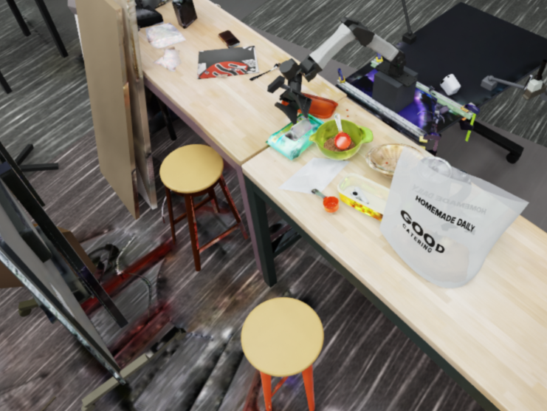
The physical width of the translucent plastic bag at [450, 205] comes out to 1.1 feet.
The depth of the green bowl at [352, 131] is 6.7 feet.
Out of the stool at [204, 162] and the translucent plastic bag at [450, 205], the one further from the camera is the stool.
